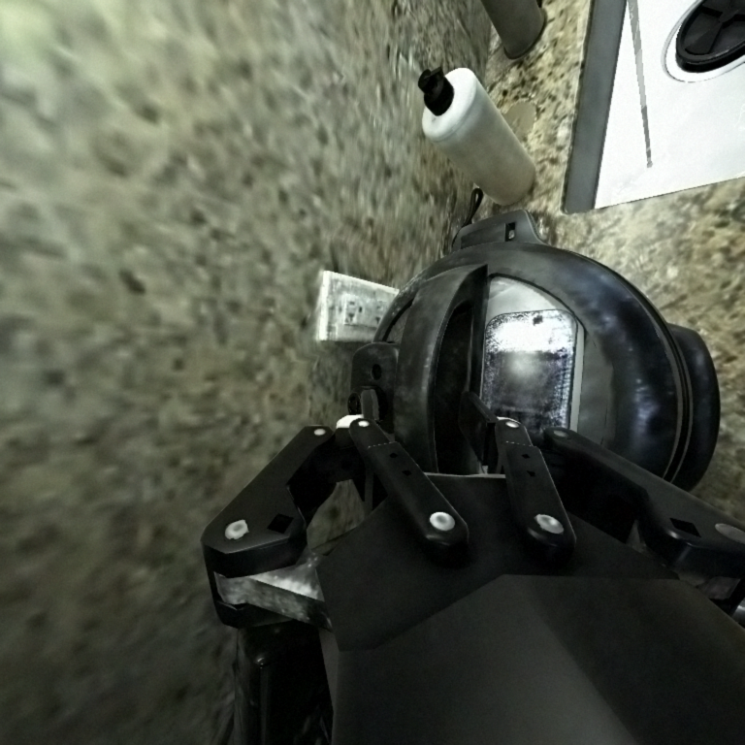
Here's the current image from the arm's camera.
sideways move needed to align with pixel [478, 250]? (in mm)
right by 51
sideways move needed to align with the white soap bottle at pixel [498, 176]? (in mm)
right by 130
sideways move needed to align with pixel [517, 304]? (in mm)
right by 66
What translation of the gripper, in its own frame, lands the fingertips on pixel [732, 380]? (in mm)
right by 307 / down by 21 / forward by 90
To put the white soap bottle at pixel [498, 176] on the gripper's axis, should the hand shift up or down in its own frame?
up
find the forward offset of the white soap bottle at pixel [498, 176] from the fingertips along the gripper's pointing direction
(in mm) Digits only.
248
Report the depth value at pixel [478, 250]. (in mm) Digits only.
205
